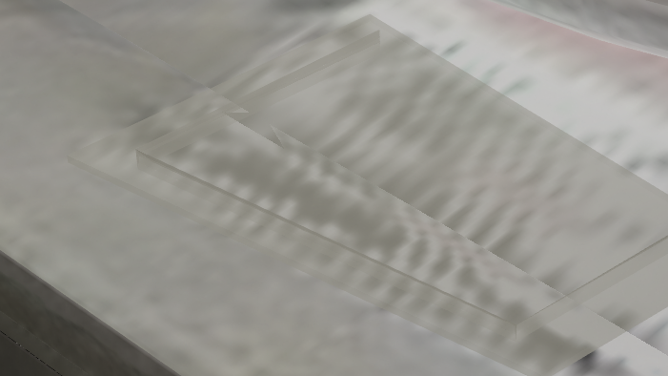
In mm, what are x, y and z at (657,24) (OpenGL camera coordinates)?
(39, 20, -254)

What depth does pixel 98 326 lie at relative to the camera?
287mm

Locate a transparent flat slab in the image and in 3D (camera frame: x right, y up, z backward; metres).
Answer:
(466, 219), at (0.019, -0.004, -0.297)

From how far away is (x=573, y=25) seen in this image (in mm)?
267

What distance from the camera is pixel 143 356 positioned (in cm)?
28.2

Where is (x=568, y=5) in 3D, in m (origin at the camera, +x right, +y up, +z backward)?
(0.029, 0.023, -0.264)

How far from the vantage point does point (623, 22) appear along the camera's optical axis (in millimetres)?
258

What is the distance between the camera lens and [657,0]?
251 millimetres

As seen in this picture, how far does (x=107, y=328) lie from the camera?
286 millimetres

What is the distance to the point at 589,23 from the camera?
263 millimetres

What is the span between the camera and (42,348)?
36.7 cm
